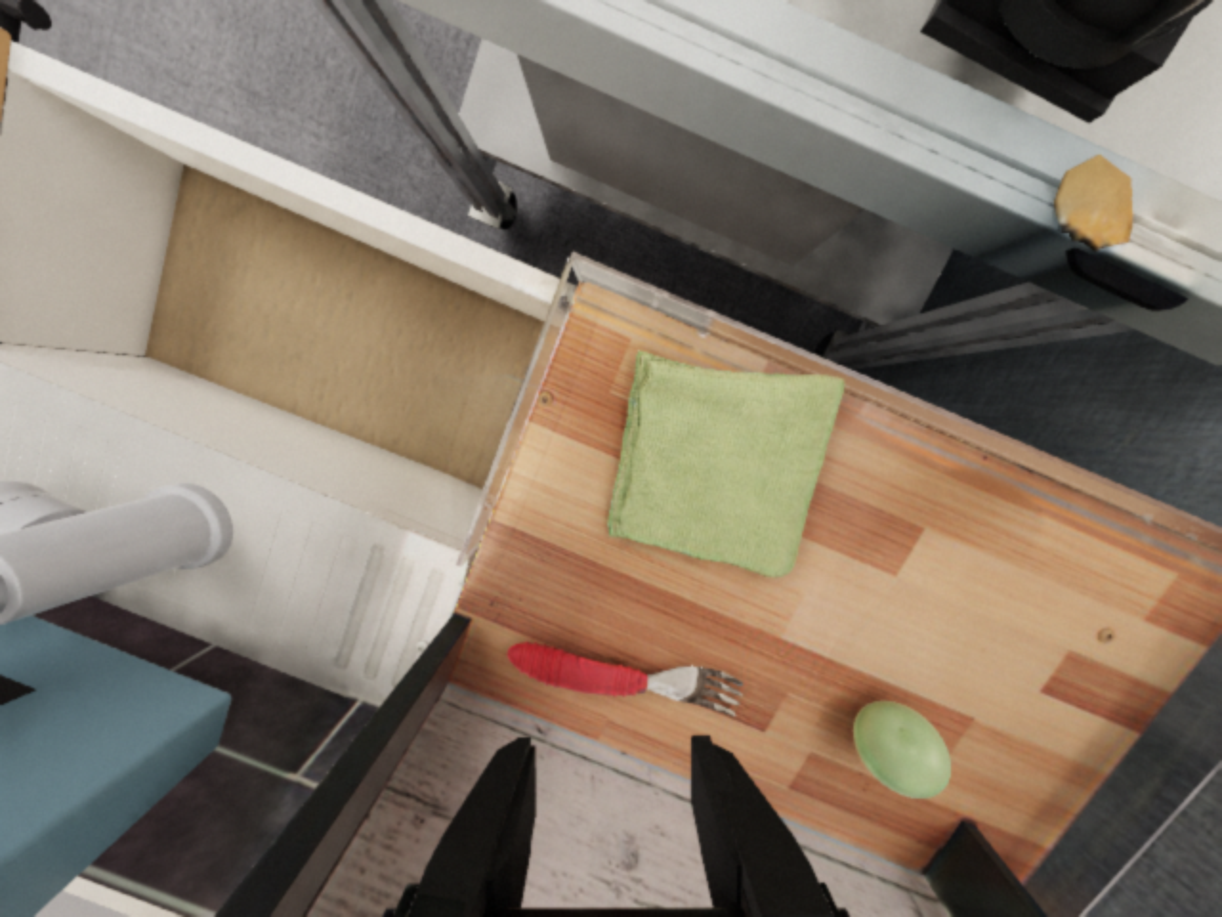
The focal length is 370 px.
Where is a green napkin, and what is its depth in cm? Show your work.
Location: (680, 480)
Edges: (622, 444), (817, 479)
Size in pixels = √((817 − 622)² + (479 − 444)²) = 198 px
Actual size ≈ 10.1 cm
Depth = focal length × actual size ÷ size in pixels = 370 × 10.1 ÷ 198 = 18.9 cm
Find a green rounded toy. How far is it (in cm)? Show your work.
Location: (898, 759)
Edges: (874, 777), (929, 722)
Size in pixels = √((929 − 874)² + (777 − 722)²) = 78 px
Actual size ≈ 4.0 cm
Depth = focal length × actual size ÷ size in pixels = 370 × 4.0 ÷ 78 = 19.0 cm
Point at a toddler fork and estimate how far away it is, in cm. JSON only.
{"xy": [688, 682], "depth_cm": 21.8}
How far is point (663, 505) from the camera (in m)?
0.20
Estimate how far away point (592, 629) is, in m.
0.22
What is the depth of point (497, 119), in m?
0.48
